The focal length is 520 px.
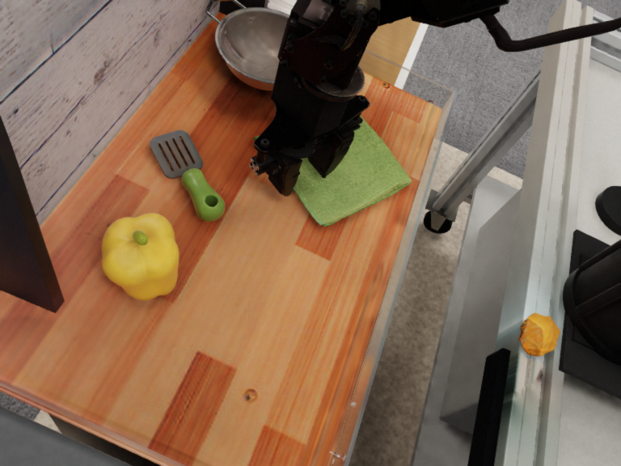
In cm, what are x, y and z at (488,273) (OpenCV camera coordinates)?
(26.5, 5.9, 76.8)

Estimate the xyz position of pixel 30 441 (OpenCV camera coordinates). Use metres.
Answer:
(-0.065, 0.048, 0.120)

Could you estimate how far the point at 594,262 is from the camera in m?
0.417

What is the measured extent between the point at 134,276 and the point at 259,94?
0.233 meters

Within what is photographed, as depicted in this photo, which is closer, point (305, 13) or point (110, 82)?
point (305, 13)

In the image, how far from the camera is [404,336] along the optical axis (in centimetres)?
97.5

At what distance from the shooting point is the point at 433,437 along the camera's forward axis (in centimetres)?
70.1

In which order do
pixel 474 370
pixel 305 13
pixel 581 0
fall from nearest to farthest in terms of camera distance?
pixel 305 13 → pixel 474 370 → pixel 581 0

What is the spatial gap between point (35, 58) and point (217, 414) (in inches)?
9.25

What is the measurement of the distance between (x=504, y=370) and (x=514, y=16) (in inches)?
59.62

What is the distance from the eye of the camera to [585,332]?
15.95 inches

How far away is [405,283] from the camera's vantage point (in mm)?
1033

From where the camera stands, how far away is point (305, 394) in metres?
0.352

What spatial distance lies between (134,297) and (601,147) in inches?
21.51

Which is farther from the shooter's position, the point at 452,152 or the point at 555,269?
the point at 452,152

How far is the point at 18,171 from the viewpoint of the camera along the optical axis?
22.7 cm

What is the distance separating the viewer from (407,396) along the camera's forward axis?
91.8cm

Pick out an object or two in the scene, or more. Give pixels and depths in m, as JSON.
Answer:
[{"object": "yellow bell pepper", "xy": [147, 256], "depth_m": 0.317}, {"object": "spatula", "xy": [214, 208], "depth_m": 0.386}]
